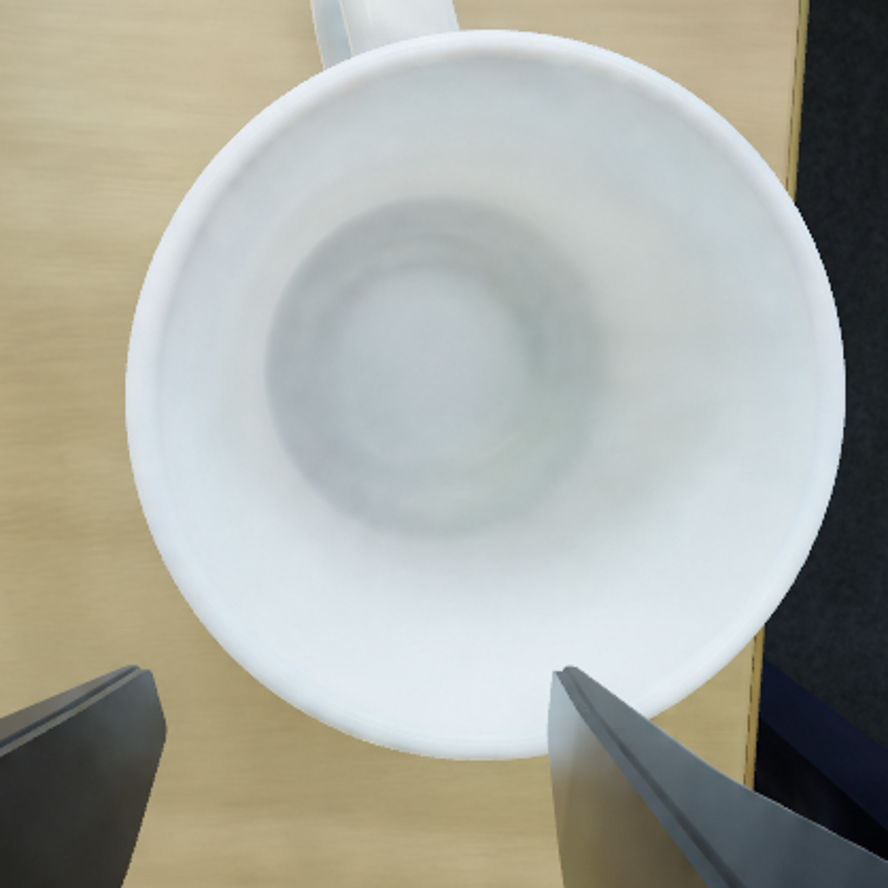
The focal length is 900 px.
Relative to the camera, the white mug @ <453, 372> sits at a depth of twenty centimetres.
The breadth of the white mug @ <453, 372> is about nine centimetres.
